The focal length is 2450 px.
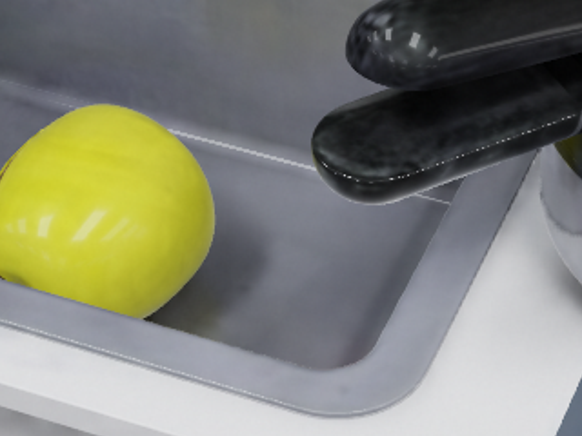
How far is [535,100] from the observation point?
577 mm

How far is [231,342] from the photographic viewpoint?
728mm

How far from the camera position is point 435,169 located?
0.563 meters

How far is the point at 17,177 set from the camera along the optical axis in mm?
711

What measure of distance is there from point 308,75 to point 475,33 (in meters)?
0.219

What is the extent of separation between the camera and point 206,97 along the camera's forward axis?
0.789m

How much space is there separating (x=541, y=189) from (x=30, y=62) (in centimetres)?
22.6

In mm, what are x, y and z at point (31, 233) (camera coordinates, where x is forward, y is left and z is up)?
(698, 74, -4)

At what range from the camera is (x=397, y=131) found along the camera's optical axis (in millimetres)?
571

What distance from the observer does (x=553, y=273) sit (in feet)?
2.128

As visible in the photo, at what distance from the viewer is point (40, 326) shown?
2.066ft

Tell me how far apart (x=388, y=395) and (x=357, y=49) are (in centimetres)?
10.2

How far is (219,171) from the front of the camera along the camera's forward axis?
2.579 ft

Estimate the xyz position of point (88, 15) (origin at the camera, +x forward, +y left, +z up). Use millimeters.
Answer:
(788, 65, 65)

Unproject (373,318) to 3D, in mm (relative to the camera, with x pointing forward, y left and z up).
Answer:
(736, -25, -30)
